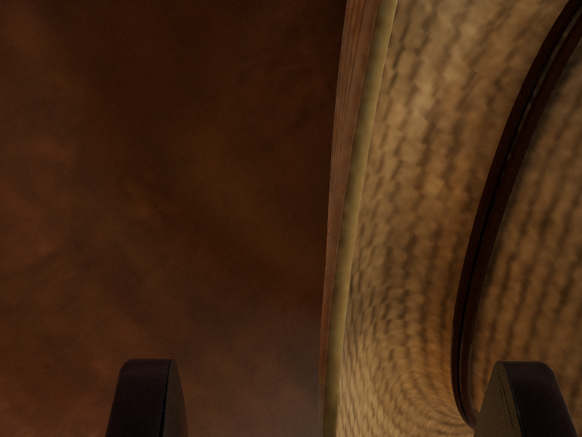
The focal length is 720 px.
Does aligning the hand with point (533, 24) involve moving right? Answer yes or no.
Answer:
yes
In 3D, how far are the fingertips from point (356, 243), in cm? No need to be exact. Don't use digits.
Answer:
five centimetres
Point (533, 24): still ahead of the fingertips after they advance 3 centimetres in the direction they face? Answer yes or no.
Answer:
yes
